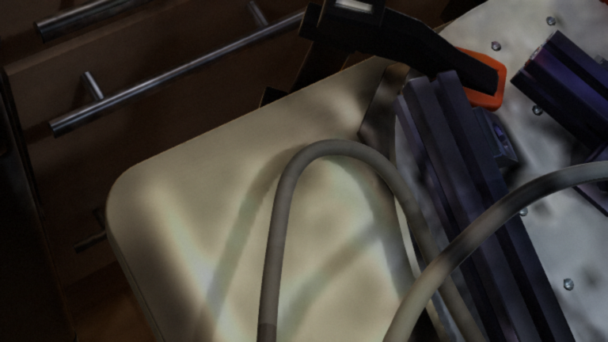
the surface at 157,13 further from lens than the surface at 572,65
Return a boolean.
True

the surface at 593,0 further from lens than the surface at 214,74
Return a boolean.
False

the surface at 437,245 further from lens than the surface at 197,18
Return a boolean.
False

From the camera, how far is the surface at 37,264?
Approx. 514 millimetres.

Give an estimate of the distance between the surface at 214,74 and the surface at 593,0.
Approx. 313 millimetres.

